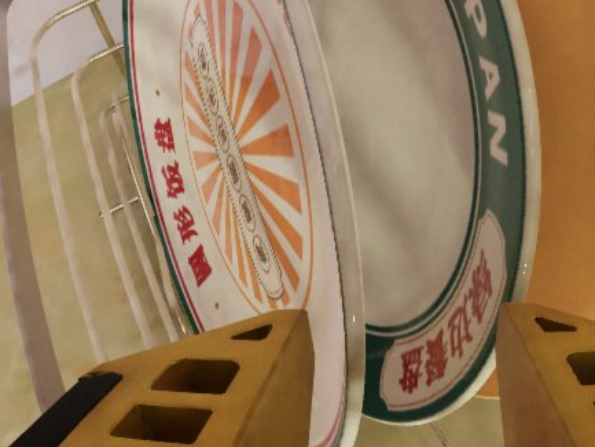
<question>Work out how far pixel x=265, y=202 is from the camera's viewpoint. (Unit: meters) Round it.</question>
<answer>0.15</answer>
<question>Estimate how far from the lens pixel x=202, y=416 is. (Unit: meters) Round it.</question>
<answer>0.07</answer>
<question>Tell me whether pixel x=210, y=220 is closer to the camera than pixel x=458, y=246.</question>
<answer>no</answer>
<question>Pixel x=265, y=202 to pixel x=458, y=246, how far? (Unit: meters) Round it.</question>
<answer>0.05</answer>
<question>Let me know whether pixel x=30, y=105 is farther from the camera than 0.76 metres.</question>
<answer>no</answer>
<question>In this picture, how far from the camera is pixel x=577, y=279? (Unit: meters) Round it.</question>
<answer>0.12</answer>
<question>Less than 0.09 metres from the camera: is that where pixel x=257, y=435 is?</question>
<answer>yes</answer>
